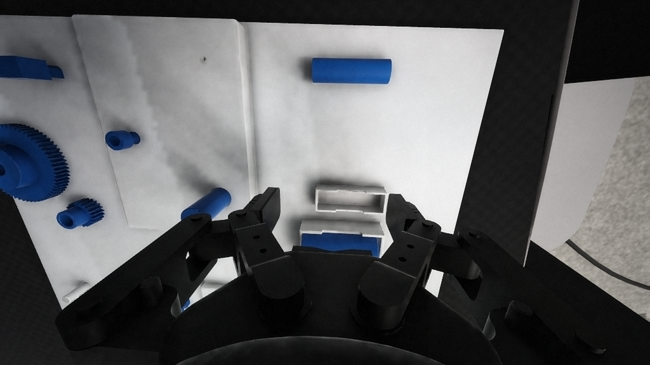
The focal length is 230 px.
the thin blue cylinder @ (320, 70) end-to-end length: 5.0 centimeters
